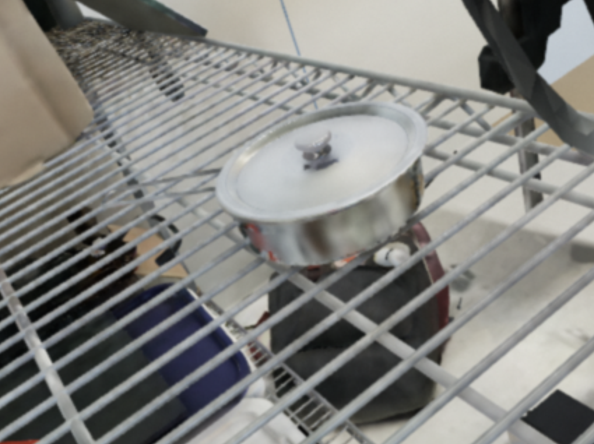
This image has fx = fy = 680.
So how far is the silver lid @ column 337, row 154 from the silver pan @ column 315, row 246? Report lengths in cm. 4.5
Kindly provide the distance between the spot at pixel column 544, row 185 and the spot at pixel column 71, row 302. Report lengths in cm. 22.7
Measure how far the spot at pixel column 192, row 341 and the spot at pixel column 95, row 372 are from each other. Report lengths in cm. 4.3
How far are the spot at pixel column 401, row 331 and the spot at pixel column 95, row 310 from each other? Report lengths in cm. 86.6
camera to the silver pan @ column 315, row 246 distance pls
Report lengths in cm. 28.3
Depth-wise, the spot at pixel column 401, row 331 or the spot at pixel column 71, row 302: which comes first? spot at pixel column 71, row 302
